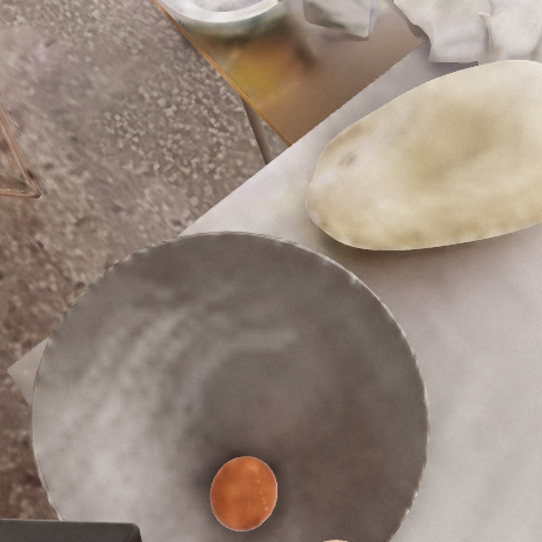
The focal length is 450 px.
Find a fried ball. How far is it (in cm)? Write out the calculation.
Pixel: (233, 487)
Edge pixels: (210, 493), (277, 493)
Apparent size = 277 - 210 = 67 px
True size: about 3.4 cm
Distance = focal length * true size / apparent size = 450 * 3.4 / 67 = 22.8 cm
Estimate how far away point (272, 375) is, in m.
0.261
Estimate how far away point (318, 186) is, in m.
0.254
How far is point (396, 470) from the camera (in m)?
0.234
